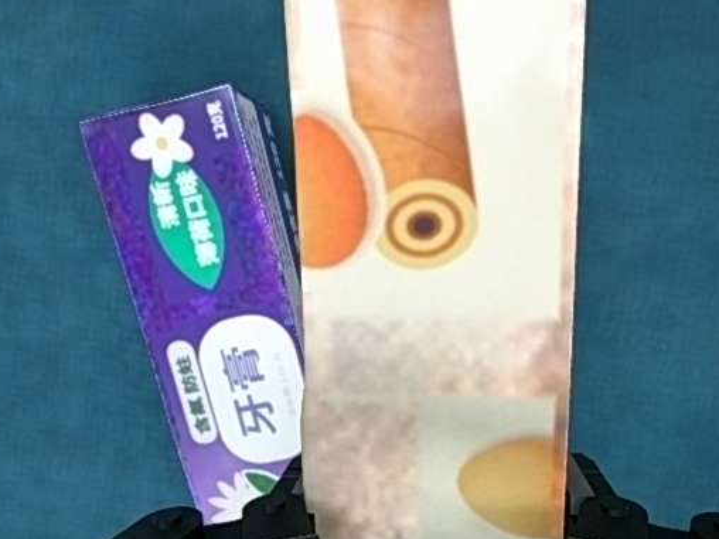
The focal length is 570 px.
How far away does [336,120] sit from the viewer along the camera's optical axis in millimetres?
107

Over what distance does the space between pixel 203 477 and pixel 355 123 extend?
0.165 m

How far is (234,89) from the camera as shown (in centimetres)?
20.5

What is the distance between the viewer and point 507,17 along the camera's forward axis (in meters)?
0.101

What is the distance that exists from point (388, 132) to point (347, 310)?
0.110 feet

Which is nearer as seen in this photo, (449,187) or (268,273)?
(449,187)

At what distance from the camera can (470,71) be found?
10.3cm

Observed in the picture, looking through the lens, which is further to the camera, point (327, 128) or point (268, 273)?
point (268, 273)

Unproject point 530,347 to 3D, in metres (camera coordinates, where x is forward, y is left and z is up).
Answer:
(0.104, -0.032, -0.015)

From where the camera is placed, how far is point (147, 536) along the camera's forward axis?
0.100 metres

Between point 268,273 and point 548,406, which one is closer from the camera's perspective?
point 548,406

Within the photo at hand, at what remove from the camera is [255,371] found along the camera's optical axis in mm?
211

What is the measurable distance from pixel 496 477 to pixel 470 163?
0.061 metres

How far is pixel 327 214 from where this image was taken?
0.109 meters

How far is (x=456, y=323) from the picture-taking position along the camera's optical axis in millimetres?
106

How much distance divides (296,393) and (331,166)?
0.401 ft

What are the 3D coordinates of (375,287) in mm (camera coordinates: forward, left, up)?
(108, -4, -4)

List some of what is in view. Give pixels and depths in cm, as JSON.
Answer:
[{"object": "wafer box", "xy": [408, 188], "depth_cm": 10.6}]
